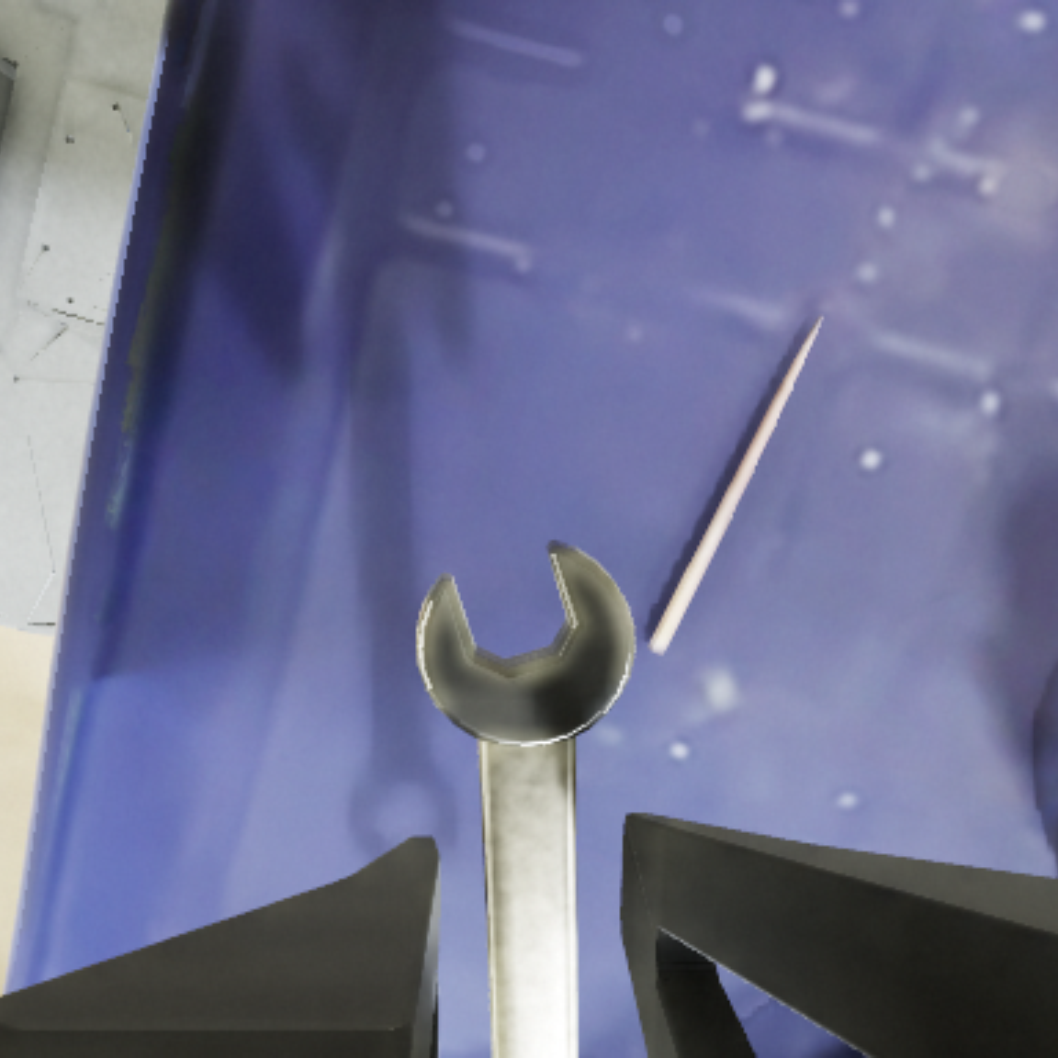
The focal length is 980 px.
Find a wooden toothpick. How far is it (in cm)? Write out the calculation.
Position in the image: (706, 546)
Edges: (654, 652), (822, 317)
Size in the image = sqrt((822 - 654)**2 + (652 - 317)**2) = 375 px
Actual size ~ 5.7 cm
Depth = focal length * actual size / size in the image = 980 * 5.7 / 375 = 14.9 cm
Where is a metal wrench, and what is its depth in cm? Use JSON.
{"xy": [519, 712], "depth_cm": 10.1}
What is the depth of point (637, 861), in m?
0.101
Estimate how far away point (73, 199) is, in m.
0.543
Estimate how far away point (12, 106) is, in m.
0.537
